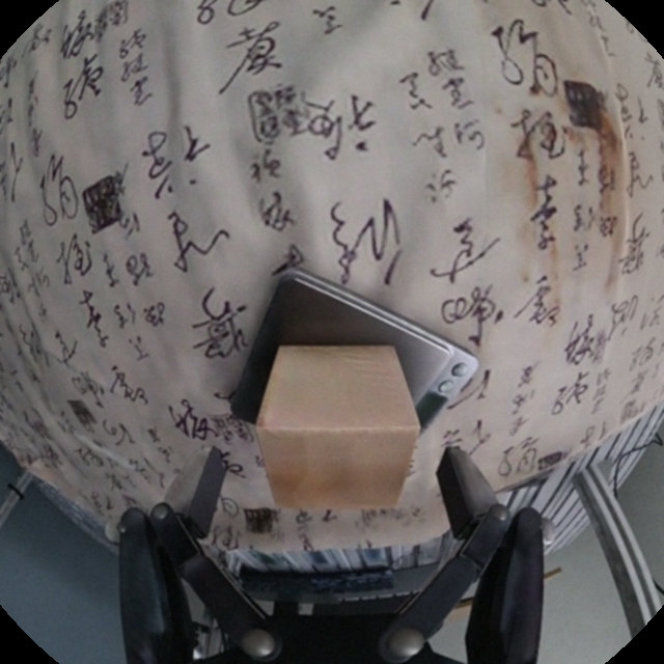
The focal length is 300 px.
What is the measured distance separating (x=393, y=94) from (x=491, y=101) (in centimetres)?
5.4

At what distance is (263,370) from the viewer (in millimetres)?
159

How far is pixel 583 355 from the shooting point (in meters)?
0.176

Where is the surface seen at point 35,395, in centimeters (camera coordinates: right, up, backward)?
(-33.4, -7.2, -20.8)

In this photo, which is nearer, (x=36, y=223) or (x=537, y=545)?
(x=537, y=545)

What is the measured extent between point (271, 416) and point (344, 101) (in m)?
0.143

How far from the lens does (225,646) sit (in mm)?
202

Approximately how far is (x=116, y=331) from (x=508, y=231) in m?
0.260

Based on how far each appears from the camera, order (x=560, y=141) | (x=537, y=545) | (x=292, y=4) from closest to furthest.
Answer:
(x=537, y=545), (x=292, y=4), (x=560, y=141)

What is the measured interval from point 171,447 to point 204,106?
10.18 inches

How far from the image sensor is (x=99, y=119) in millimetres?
105

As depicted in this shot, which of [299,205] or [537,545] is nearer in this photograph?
[537,545]

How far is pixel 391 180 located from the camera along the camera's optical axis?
13.1cm

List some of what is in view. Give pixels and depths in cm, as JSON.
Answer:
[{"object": "black keyboard", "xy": [379, 583], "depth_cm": 35.6}, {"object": "light wooden block", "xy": [363, 418], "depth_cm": 10.4}]

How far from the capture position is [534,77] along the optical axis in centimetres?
9.4

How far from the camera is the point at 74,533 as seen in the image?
420 millimetres

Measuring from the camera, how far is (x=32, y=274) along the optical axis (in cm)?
14.9

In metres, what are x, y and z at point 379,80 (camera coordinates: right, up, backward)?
(0.023, 0.123, -0.106)
